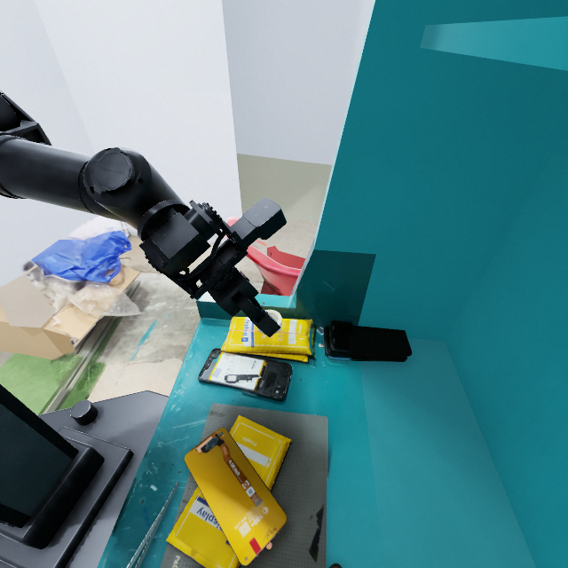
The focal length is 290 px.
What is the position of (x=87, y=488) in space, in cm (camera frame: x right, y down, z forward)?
(-45.7, 47.6, 67.9)

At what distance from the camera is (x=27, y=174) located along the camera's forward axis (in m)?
0.357

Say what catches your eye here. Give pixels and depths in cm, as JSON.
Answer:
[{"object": "yellow packet", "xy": [188, 539], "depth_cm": 36.0}, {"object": "metal tweezers", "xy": [134, 557], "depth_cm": 34.7}, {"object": "grey anti-slip mat", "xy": [309, 524], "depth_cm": 37.6}, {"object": "open black phone", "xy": [273, 378], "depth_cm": 53.4}, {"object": "phone screen", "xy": [226, 485], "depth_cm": 39.9}]

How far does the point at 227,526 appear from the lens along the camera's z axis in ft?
1.200

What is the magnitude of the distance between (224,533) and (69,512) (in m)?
0.526

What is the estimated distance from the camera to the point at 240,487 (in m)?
0.398

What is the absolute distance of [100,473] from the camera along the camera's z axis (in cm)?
70.2

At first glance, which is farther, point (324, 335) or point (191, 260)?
point (324, 335)

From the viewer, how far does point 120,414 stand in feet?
2.755

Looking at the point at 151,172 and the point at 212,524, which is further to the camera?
the point at 212,524

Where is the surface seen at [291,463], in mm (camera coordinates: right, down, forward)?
(11, 264, 429)

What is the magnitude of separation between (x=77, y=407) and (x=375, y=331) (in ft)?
2.691

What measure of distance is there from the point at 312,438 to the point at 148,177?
1.419 feet

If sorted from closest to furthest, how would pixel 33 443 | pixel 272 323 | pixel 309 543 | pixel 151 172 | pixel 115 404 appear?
pixel 151 172
pixel 309 543
pixel 272 323
pixel 33 443
pixel 115 404

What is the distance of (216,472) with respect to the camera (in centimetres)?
41.2

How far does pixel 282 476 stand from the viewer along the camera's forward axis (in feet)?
1.367

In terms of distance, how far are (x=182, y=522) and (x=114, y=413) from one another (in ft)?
1.960

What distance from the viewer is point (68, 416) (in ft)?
2.739
